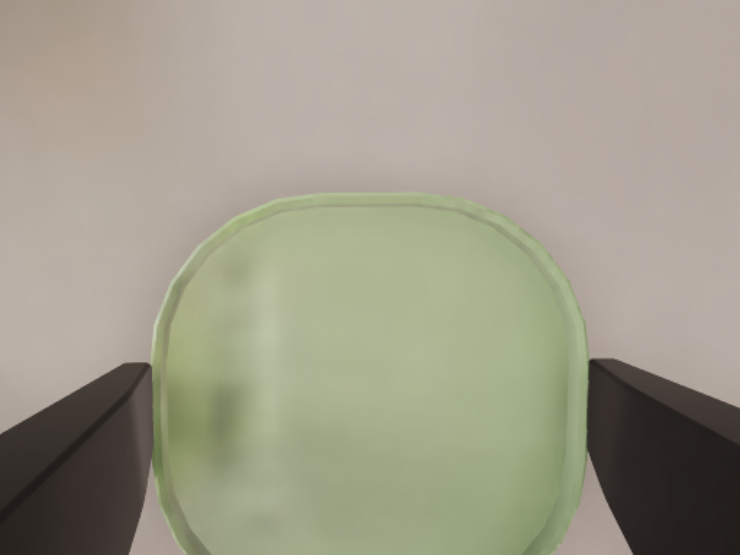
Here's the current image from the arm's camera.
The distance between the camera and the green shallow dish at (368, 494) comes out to 11.3 centimetres.
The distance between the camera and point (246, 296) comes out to 11.1 centimetres.
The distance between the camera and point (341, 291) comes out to 11.2 centimetres.
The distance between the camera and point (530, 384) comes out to 11.5 centimetres.
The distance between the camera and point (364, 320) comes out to 11.3 centimetres.
